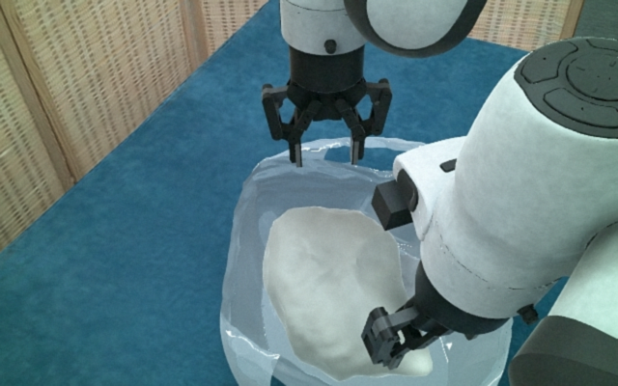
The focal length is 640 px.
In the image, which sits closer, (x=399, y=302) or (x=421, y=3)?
(x=421, y=3)

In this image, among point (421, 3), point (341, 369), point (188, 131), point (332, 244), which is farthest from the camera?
point (188, 131)

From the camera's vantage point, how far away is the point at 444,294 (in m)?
0.41

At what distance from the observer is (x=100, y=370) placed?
729mm

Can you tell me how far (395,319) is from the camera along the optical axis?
18.56 inches

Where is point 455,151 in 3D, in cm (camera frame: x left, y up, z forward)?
(-10.2, 2.9, 44.7)

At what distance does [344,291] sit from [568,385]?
42.5 centimetres

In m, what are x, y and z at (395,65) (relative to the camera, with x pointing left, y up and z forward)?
(-0.152, 0.225, 1.130)

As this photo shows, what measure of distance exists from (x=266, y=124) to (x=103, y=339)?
1.392 ft

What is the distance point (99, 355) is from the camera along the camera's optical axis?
2.435ft

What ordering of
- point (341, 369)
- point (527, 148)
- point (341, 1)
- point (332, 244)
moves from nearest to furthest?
point (527, 148) < point (341, 1) < point (341, 369) < point (332, 244)

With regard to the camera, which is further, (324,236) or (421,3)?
(324,236)

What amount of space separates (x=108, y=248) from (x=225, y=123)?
11.35 inches

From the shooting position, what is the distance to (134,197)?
0.92 meters

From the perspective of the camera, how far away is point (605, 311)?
0.889ft

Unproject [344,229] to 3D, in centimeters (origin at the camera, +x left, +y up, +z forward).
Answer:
(-4.0, -4.1, 72.9)

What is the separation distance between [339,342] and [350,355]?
0.69 inches

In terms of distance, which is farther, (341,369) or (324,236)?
(324,236)

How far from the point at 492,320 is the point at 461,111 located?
0.66m

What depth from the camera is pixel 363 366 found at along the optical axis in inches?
25.80

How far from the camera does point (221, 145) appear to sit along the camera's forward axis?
99.2 centimetres

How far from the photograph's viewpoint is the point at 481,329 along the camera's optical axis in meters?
0.44

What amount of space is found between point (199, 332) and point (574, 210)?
54.8 cm
